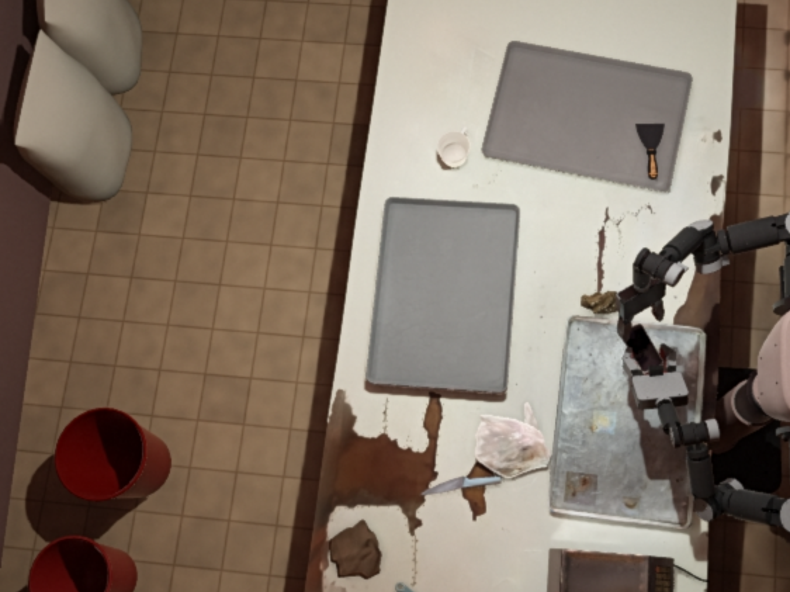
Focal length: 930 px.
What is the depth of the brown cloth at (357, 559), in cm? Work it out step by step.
Physical size ~ 17.3 cm
Edges: (344, 529), (367, 579)
Size in the image = sqrt((367 - 344)**2 + (579 - 529)**2) = 55 px
Depth = focal length * physical size / size in the image = 930 * 17.3 / 55 = 292.5 cm
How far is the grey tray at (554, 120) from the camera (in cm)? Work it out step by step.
Physical size ~ 66.2 cm
Edges: (494, 96), (681, 133)
Size in the image = sqrt((681 - 494)**2 + (133 - 96)**2) = 191 px
Depth = focal length * physical size / size in the image = 930 * 66.2 / 191 = 322.3 cm
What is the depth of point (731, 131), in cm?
412.7
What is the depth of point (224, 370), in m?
4.018
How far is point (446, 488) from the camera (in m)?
2.974
